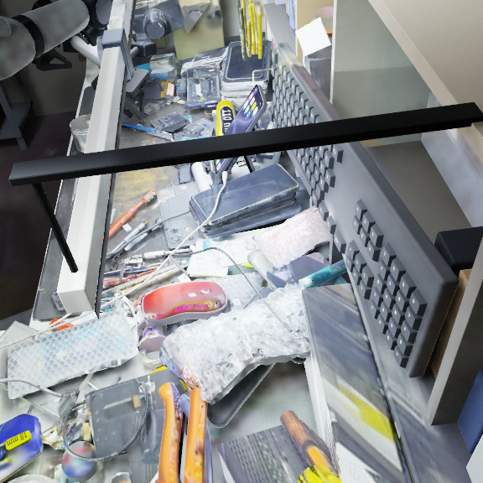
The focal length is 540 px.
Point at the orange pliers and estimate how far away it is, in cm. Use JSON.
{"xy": [169, 397], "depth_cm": 58.7}
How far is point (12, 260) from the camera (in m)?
2.262
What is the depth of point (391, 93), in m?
0.700
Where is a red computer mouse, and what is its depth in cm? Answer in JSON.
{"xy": [188, 303], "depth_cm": 71.3}
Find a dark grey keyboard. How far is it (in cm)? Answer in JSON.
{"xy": [350, 205], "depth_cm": 57.0}
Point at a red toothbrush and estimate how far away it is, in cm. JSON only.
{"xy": [115, 226], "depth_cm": 90.4}
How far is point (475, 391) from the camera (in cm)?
41.9
